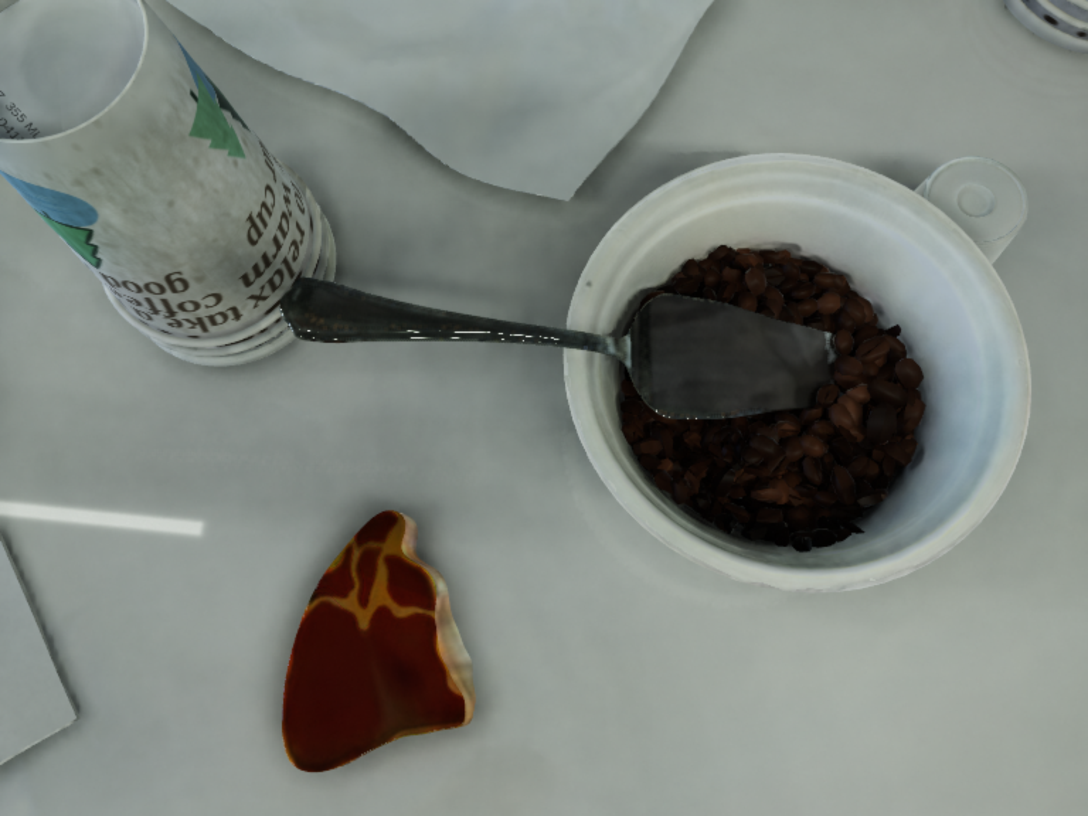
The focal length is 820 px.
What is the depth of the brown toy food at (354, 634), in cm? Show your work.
True span: about 6.6 cm
Endpoints: (331, 563), (390, 742)
Span in the image = sqrt((390 - 331)^2 + (742 - 563)^2) = 188 px
Distance = focal length * true span / span in the image = 820 * 6.6 / 188 = 28.8 cm
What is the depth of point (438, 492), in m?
0.323
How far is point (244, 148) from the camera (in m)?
0.272
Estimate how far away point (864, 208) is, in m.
0.297
